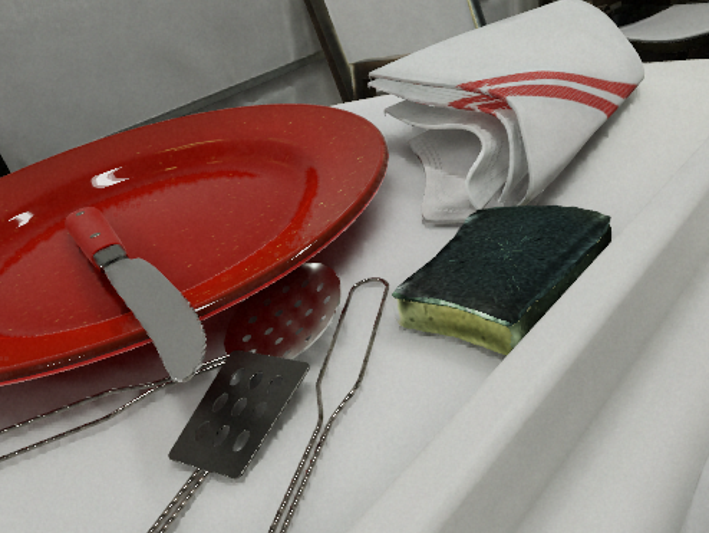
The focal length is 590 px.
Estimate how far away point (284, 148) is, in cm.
33.6
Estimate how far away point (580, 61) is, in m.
0.301
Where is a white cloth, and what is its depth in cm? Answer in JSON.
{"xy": [472, 147], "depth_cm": 30.9}
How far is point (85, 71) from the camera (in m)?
1.071
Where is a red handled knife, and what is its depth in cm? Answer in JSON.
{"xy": [170, 341], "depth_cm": 16.8}
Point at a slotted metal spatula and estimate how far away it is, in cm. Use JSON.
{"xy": [193, 448], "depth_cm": 16.2}
